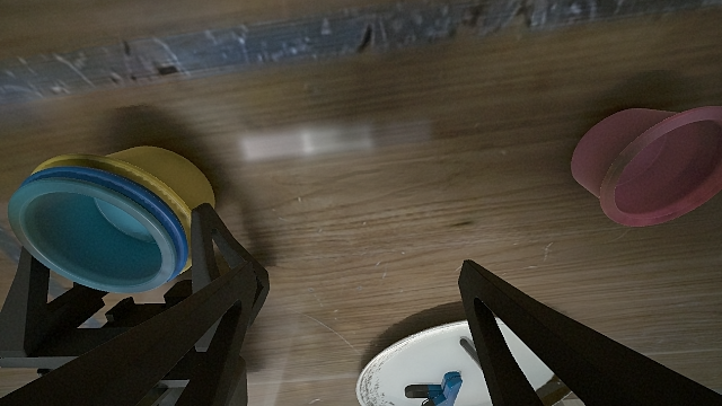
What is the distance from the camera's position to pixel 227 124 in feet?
0.531

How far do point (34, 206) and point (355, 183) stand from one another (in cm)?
16.8

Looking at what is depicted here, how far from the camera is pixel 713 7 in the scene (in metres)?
0.136

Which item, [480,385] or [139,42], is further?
[480,385]

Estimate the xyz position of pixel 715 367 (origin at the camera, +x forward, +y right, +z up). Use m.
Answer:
(0.330, 0.453, -0.210)

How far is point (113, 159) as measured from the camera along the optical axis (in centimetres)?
12.5

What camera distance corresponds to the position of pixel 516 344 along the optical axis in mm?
285

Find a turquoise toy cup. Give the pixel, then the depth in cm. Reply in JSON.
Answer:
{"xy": [56, 211], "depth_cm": 14.0}

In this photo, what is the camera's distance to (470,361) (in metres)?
0.301

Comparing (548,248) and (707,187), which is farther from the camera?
(548,248)

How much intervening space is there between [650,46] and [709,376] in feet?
1.566

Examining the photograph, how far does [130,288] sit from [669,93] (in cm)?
34.3

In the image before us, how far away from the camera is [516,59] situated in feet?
0.480

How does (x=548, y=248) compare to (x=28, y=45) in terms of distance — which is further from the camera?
(x=548, y=248)

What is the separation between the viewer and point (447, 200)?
0.635 ft

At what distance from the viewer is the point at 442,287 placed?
24.2 centimetres

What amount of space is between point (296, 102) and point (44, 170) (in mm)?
122

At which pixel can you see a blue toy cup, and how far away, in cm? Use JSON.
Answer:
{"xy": [121, 183], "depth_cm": 12.3}

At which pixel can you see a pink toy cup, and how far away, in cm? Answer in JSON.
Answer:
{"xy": [657, 155], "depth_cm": 17.0}

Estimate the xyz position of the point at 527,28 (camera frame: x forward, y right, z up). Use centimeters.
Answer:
(13.9, 9.0, 9.4)
